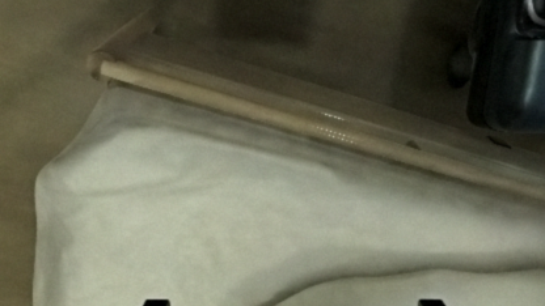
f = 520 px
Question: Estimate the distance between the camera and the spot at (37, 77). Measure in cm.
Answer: 133.2 cm

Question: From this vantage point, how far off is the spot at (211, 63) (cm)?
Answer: 96.8 cm

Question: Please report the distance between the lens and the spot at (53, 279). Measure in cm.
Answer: 81.3 cm

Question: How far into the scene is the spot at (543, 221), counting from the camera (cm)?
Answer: 82.1 cm

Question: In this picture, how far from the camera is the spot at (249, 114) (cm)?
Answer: 82.6 cm

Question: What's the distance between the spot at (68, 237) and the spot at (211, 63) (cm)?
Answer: 40.2 cm

